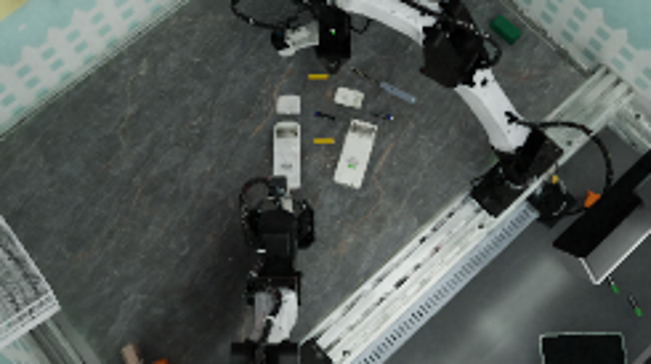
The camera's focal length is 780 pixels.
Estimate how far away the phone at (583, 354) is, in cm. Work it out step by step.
Actual size ~ 15.7 cm
Edge pixels: (539, 354), (627, 354)
Size in pixels = 627 - 539 = 88 px
Distance = focal length * actual size / size in pixels = 780 * 15.7 / 88 = 139.2 cm
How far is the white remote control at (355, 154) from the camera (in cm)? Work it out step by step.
Actual size ~ 13.9 cm
Edge pixels: (346, 185), (365, 122)
Size in pixels = sqrt((365 - 346)**2 + (185 - 122)**2) = 66 px
Distance = focal length * actual size / size in pixels = 780 * 13.9 / 66 = 164.3 cm
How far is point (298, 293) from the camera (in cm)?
124.2
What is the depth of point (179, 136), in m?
1.584
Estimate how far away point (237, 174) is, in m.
1.551
